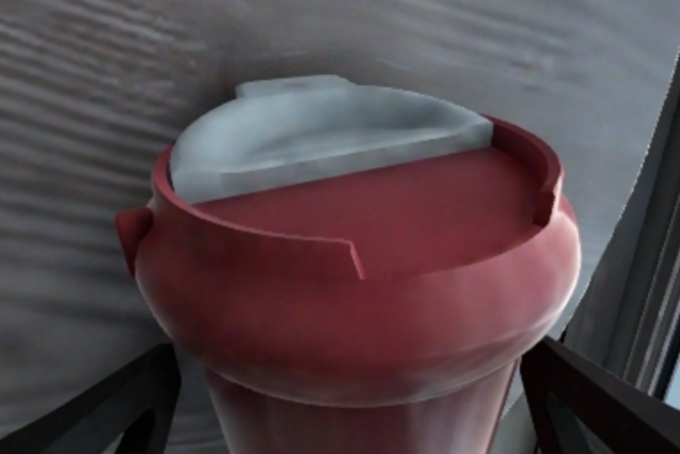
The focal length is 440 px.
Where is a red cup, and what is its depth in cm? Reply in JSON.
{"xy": [396, 346], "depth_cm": 5.5}
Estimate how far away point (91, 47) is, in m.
0.103
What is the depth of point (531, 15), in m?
0.142
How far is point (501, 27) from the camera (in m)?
0.140
